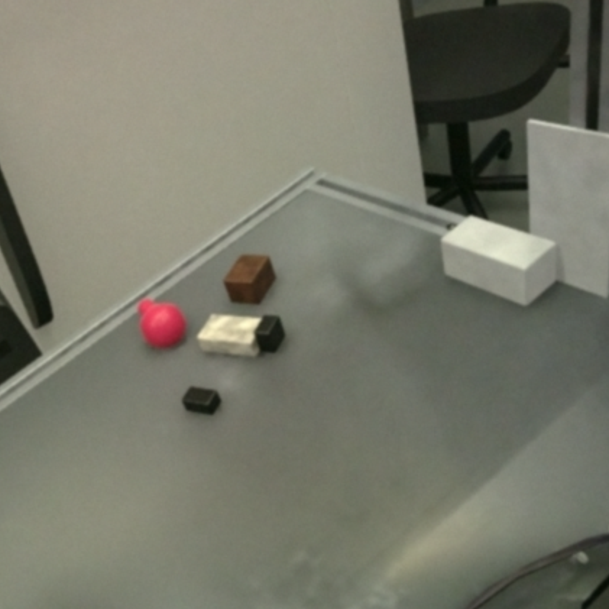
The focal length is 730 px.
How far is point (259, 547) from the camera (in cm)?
61.9
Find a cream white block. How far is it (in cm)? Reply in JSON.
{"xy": [227, 327], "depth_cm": 80.0}
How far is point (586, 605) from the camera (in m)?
0.513
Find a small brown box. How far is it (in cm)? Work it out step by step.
Position in the image: (240, 278)
Edge pixels: (234, 302), (265, 256)
Apparent size = sqrt((265 - 234)^2 + (302 - 256)^2) = 55 px
Physical size: about 6.3 cm
Depth = focal length * physical size / apparent size = 730 * 6.3 / 55 = 83.6 cm
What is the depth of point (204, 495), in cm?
67.8
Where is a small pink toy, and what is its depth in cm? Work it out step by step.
Position in the image: (165, 323)
Edge pixels: (140, 320), (184, 329)
Apparent size = sqrt((184 - 140)^2 + (329 - 320)^2) = 45 px
Physical size: about 5.2 cm
Depth = focal length * physical size / apparent size = 730 * 5.2 / 45 = 84.4 cm
